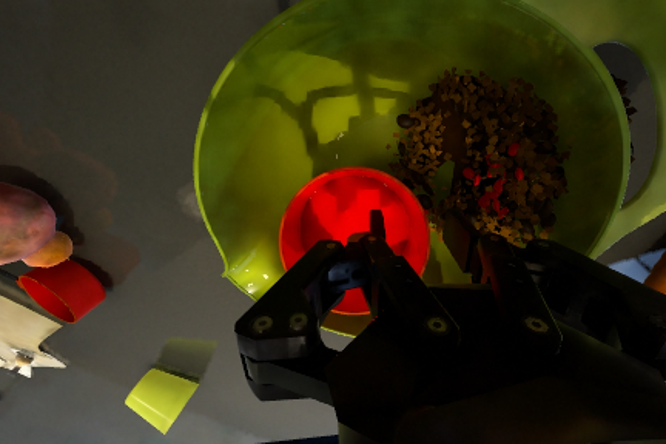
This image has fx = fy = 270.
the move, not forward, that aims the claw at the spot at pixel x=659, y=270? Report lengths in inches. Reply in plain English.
7.6 inches right and 1.9 inches down in the gripper's own frame.
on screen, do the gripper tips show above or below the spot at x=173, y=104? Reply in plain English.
The gripper tips appear below the spot at x=173, y=104 in the picture.
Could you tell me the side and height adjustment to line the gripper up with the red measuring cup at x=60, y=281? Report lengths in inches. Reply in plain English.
13.7 inches left and 4.2 inches down.
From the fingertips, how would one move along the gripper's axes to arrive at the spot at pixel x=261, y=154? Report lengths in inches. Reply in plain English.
Move the gripper 3.7 inches left, 1.5 inches up and 0.6 inches forward.
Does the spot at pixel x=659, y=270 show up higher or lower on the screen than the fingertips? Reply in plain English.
In the camera image, the spot at pixel x=659, y=270 appears lower than the fingertips.
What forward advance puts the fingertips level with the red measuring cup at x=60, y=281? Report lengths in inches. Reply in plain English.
I'd say 3.0 inches.
